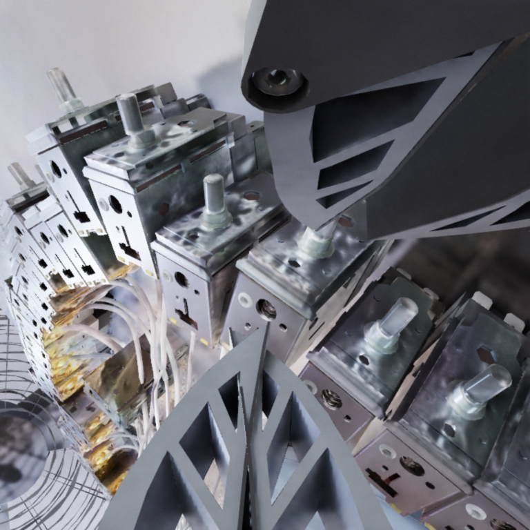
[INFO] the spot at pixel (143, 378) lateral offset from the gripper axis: 8 cm to the left
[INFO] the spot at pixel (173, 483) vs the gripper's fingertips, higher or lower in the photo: lower
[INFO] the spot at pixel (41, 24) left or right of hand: left
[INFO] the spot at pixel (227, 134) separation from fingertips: 7 cm
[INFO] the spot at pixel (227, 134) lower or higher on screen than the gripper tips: higher
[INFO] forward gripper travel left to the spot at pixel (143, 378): 12 cm
